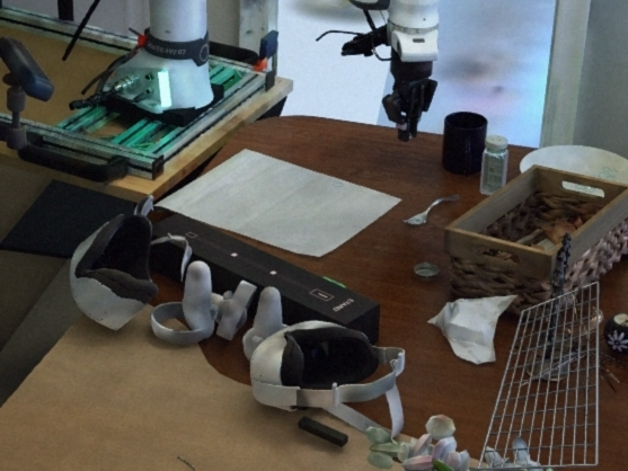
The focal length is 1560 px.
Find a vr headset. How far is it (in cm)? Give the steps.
Pixel: (291, 375)
Endpoints: (254, 350), (399, 393)
Span in pixels = √((399 - 254)² + (393 - 350)²) = 151 px
Physical span ≈ 21.5 cm
Depth = focal length · physical span / span in pixels = 1560 · 21.5 / 151 = 222.1 cm
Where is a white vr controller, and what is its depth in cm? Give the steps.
Pixel: (197, 273)
Endpoints: (165, 341), (211, 286)
Span in pixels = √((211 - 165)² + (341 - 286)²) = 72 px
Physical span ≈ 11.0 cm
Depth = focal length · physical span / span in pixels = 1560 · 11.0 / 72 = 238.3 cm
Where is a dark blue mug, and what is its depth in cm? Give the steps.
Pixel: (471, 136)
Endpoints: (461, 174), (467, 111)
Span in pixels = √((467 - 461)² + (174 - 111)²) = 63 px
Physical span ≈ 12.3 cm
Depth = focal length · physical span / span in pixels = 1560 · 12.3 / 63 = 304.6 cm
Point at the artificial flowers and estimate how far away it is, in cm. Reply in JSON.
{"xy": [448, 456], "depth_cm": 196.9}
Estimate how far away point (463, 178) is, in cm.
290.9
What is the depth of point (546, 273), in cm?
239.6
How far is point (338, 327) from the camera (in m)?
2.255
